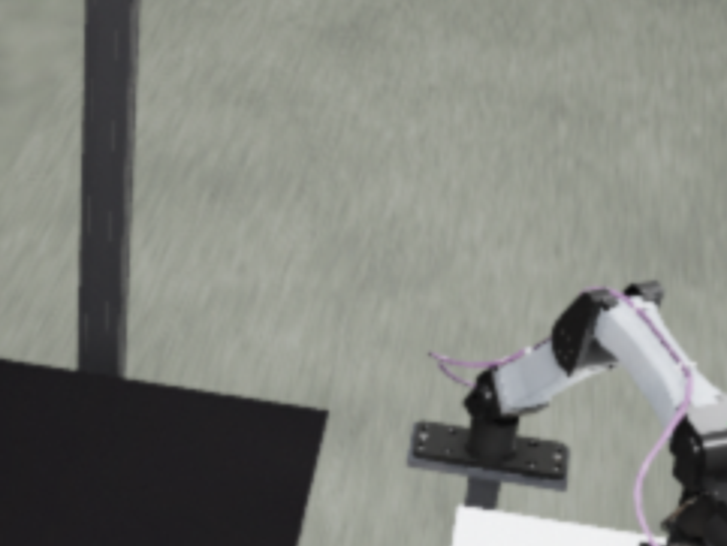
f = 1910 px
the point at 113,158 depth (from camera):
3.23 m
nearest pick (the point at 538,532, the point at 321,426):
the point at 538,532
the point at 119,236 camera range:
3.30 m
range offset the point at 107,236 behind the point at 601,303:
1.22 m
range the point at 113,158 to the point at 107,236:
0.15 m
